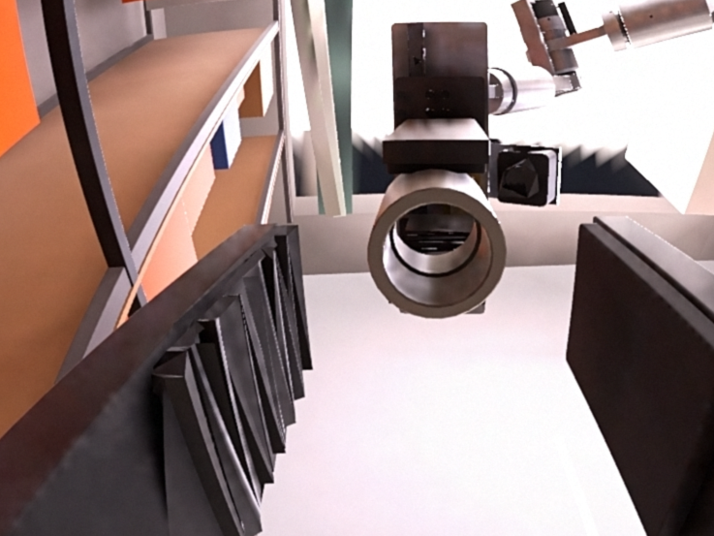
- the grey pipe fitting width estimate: 3.1 cm
